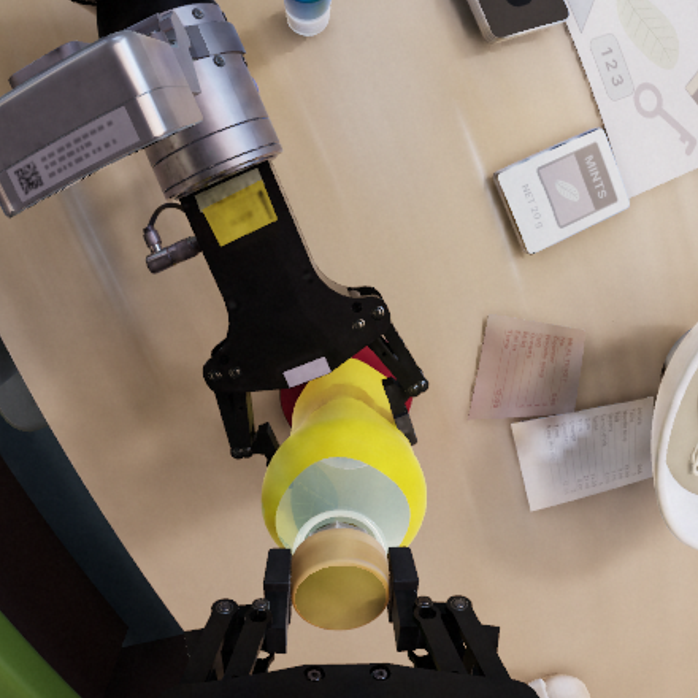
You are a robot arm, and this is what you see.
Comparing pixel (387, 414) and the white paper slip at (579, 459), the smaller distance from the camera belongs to pixel (387, 414).
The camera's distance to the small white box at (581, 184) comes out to 36 centimetres.
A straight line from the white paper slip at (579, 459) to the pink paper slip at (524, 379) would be 9 centimetres long.
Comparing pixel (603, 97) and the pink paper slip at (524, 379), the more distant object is the pink paper slip at (524, 379).
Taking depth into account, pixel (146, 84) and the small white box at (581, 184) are 33 centimetres apart.
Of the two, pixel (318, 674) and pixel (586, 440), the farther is pixel (586, 440).
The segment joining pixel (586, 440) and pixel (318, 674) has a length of 36 centimetres.
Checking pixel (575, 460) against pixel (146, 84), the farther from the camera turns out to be pixel (575, 460).
